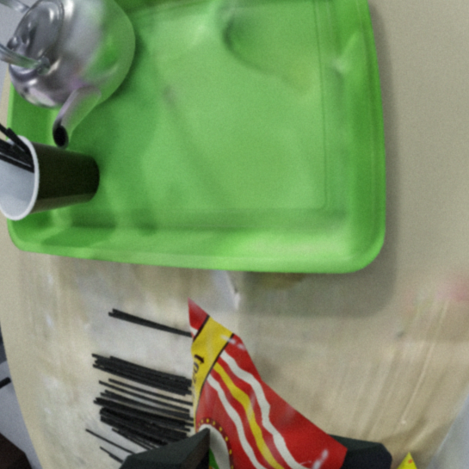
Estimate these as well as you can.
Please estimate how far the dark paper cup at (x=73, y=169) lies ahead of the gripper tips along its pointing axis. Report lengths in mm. About 86 mm.
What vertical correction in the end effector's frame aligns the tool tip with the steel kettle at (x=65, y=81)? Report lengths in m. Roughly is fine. Up 0.23 m.
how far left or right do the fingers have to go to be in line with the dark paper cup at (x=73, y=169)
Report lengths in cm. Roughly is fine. Left 15 cm.
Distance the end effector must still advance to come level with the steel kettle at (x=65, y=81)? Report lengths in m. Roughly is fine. About 0.04 m.
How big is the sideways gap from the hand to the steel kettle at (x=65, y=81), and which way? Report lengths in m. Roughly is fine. Left 0.14 m.
